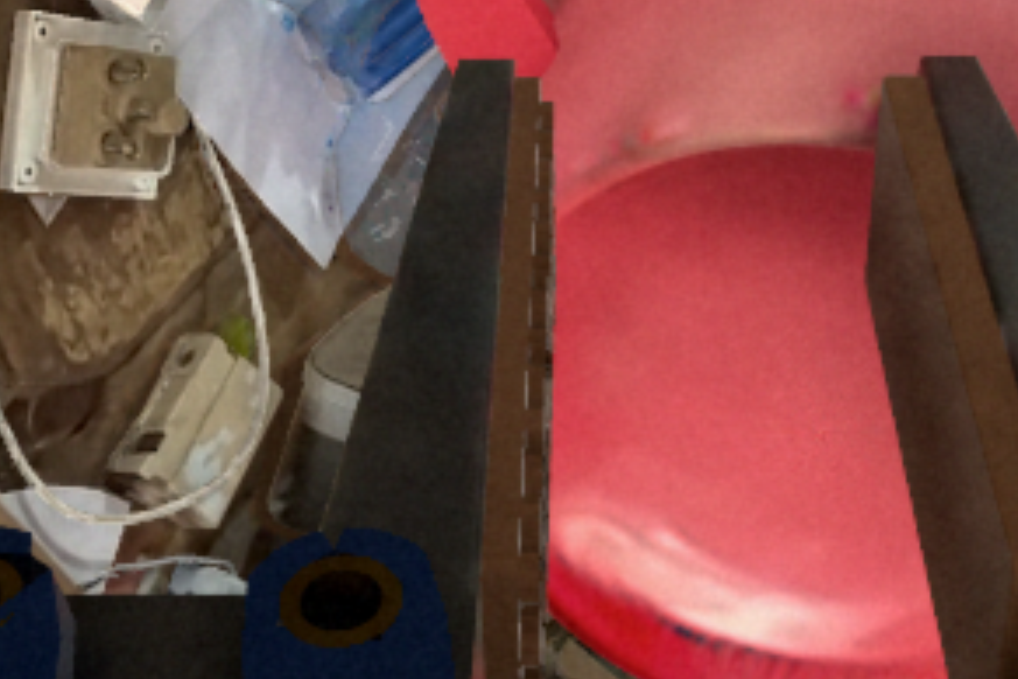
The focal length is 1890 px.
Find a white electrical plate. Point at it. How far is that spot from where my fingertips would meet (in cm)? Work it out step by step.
Where the fingertips would meet: at (715, 191), depth ≈ 15.0 cm
White electrical plate: at (82, 113), depth ≈ 69.1 cm
Ahead = object depth - fingertip depth = 69.1 - 15.0 = 54.1 cm
Right of the fingertips ≈ -19.6 cm
Down from the fingertips ≈ 0.5 cm
Straight-line distance = sqrt(ahead^2 + right^2 + down^2) = sqrt(54.1^2 + (-19.6)^2 + 0.5^2) = 57.5 cm
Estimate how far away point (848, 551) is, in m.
0.189
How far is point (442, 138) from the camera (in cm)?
13.6
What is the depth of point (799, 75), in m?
0.157
